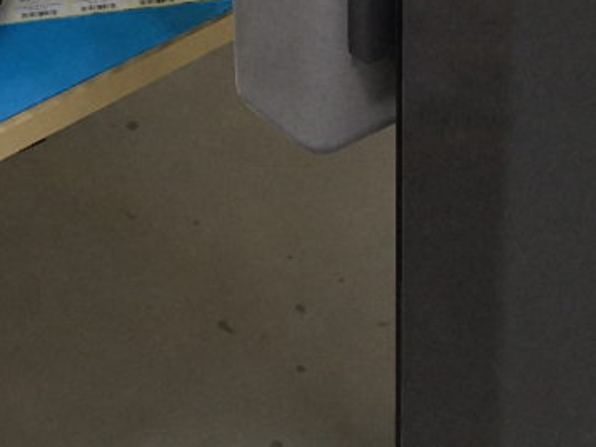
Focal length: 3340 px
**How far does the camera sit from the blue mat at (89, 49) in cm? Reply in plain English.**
Looks like 228 centimeters.

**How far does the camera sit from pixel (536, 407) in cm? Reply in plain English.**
Looks like 201 centimeters.

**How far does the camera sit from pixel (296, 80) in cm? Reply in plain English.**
Looks like 196 centimeters.

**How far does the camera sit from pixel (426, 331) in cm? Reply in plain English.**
Looks like 203 centimeters.

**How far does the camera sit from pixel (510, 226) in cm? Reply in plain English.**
Looks like 190 centimeters.

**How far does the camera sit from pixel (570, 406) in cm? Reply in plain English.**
Looks like 203 centimeters.

